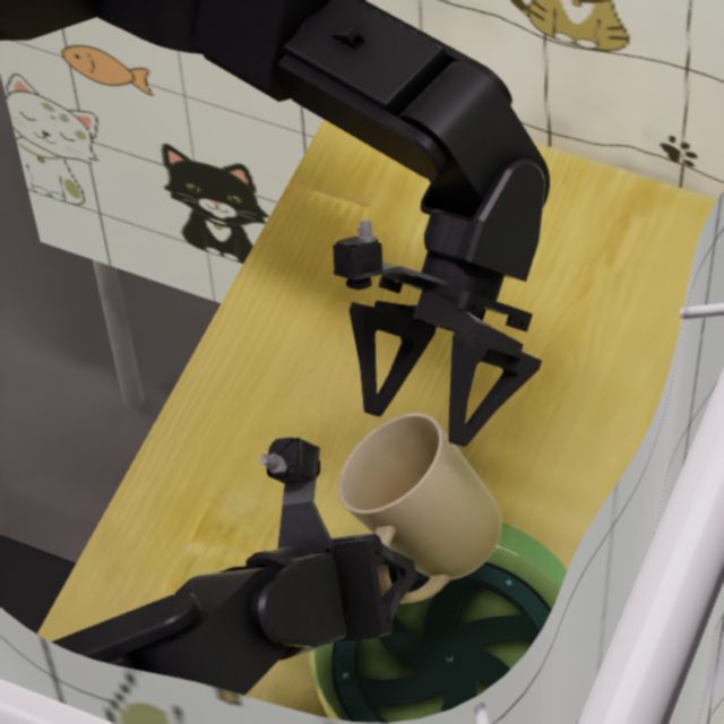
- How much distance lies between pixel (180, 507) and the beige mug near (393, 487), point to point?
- approx. 0.21 m
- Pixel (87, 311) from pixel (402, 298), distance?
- approx. 0.99 m
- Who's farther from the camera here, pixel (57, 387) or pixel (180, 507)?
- pixel (57, 387)
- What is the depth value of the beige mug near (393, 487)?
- approx. 1.81 m
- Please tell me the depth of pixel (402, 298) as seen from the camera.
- approx. 2.04 m
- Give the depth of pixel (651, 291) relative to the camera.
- approx. 2.04 m
